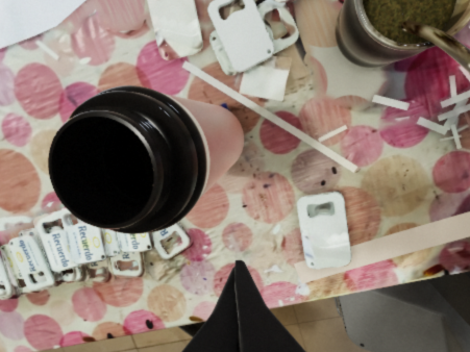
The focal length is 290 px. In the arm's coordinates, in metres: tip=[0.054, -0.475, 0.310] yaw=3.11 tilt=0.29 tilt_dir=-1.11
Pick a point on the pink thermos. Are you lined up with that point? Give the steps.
Pink thermos: at (125, 152)
Going straight down, the gripper lands at: (264, 173)
Gap right in the image ≈ -0.092 m
Gap up in the image ≈ 0.037 m
Image right, in the arm's axes = (cos(yaw), sin(yaw)) = (cos(3.11), sin(3.11)) = (-1.000, 0.032)
Image up, in the arm's axes = (-sin(yaw), cos(yaw)) = (-0.032, -1.000)
Move = gap right × image right + gap up × image up = -0.092 × (-1.000, 0.032) + 0.037 × (-0.032, -1.000) = (0.091, -0.040) m
Goal = tip + move = (0.054, -0.475) + (0.091, -0.040) = (0.145, -0.515) m
Distance to move = √(0.091² + (-0.040)²) = 0.099 m
Lined up (within 0.02 m)? 0.099 ≥ 0.02, so no
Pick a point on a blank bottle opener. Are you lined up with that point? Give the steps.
Blank bottle opener: at (253, 45)
Going straight down, the gripper lands at: (264, 173)
Gap right in the image ≈ -0.011 m
Gap up in the image ≈ 0.132 m
Image right, in the arm's axes = (cos(yaw), sin(yaw)) = (cos(3.11), sin(3.11)) = (-1.000, 0.032)
Image up, in the arm's axes = (-sin(yaw), cos(yaw)) = (-0.032, -1.000)
Move = gap right × image right + gap up × image up = -0.011 × (-1.000, 0.032) + 0.132 × (-0.032, -1.000) = (0.007, -0.132) m
Goal = tip + move = (0.054, -0.475) + (0.007, -0.132) = (0.061, -0.607) m
Distance to move = √(0.007² + (-0.132)²) = 0.132 m
Lined up (within 0.02 m)? 0.132 ≥ 0.02, so no
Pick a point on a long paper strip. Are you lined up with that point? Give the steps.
Long paper strip: at (368, 252)
Going straight down, the gripper lands at: (264, 173)
Gap right in the image ≈ 0.117 m
Gap up in the image ≈ -0.088 m
Image right, in the arm's axes = (cos(yaw), sin(yaw)) = (cos(3.11), sin(3.11)) = (-1.000, 0.032)
Image up, in the arm's axes = (-sin(yaw), cos(yaw)) = (-0.032, -1.000)
Move = gap right × image right + gap up × image up = 0.117 × (-1.000, 0.032) + (-0.088) × (-0.032, -1.000) = (-0.114, 0.092) m
Goal = tip + move = (0.054, -0.475) + (-0.114, 0.092) = (-0.060, -0.383) m
Distance to move = √((-0.114)² + 0.092²) = 0.146 m
Lined up (within 0.02 m)? 0.146 ≥ 0.02, so no
